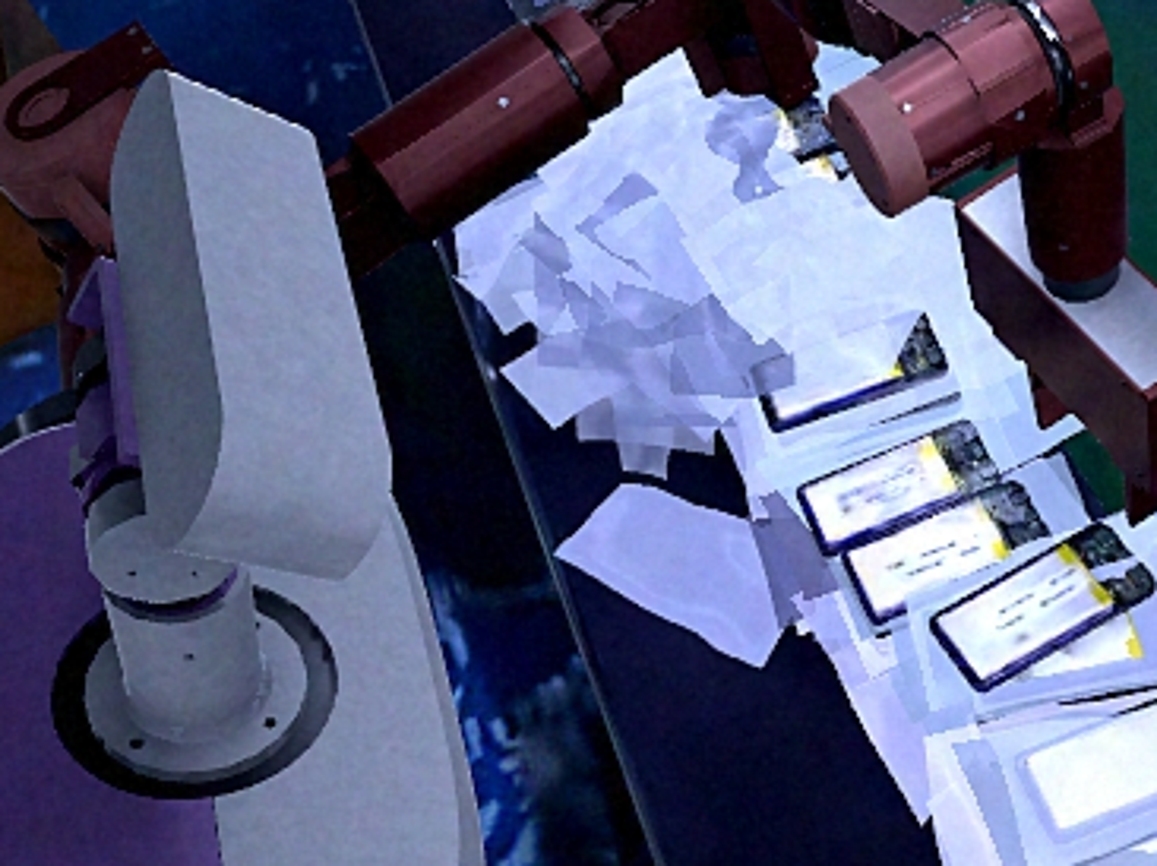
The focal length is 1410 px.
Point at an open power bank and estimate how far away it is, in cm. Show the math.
Pixel: (972, 630)
Edges: (951, 658), (1133, 553)
Size in the image = sqrt((1133 - 951)^2 + (658 - 553)^2) = 210 px
Real size ≈ 13.9 cm
Depth = focal length * real size / size in the image = 1410 * 13.9 / 210 = 93.3 cm
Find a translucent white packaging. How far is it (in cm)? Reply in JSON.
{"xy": [1051, 772], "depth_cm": 87.6}
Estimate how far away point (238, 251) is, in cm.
34.6
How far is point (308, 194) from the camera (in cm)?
38.1
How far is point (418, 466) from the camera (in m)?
2.160
